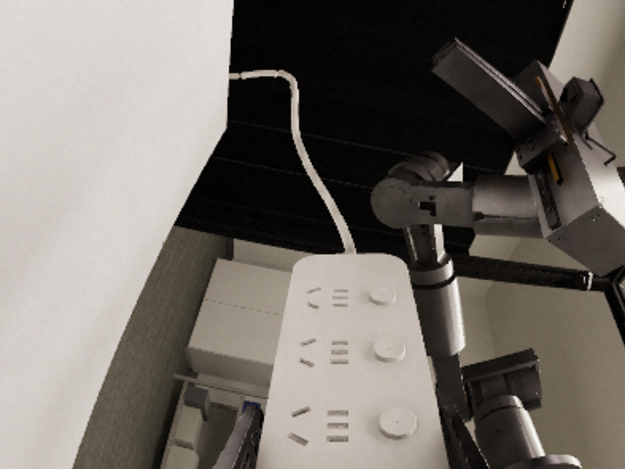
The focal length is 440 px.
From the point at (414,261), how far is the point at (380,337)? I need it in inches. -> 16.8
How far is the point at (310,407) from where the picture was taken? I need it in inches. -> 6.5
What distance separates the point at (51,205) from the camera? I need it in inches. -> 7.7
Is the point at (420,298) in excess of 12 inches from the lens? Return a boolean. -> true
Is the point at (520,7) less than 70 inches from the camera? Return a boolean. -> true
